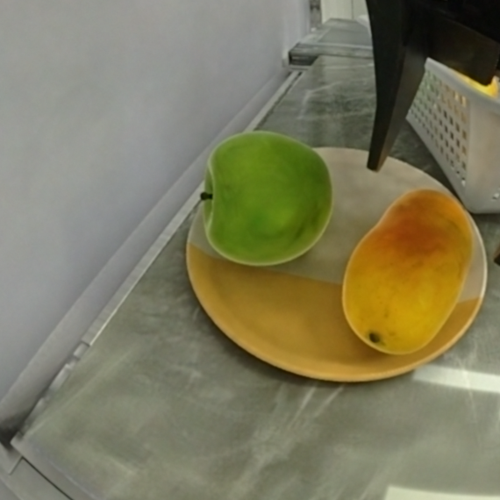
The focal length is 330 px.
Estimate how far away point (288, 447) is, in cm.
12.8
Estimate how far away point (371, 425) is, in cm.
12.7
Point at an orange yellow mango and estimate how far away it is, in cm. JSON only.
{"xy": [384, 305], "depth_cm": 12.1}
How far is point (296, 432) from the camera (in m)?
0.133
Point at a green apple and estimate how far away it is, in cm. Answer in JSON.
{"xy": [279, 210], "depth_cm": 15.7}
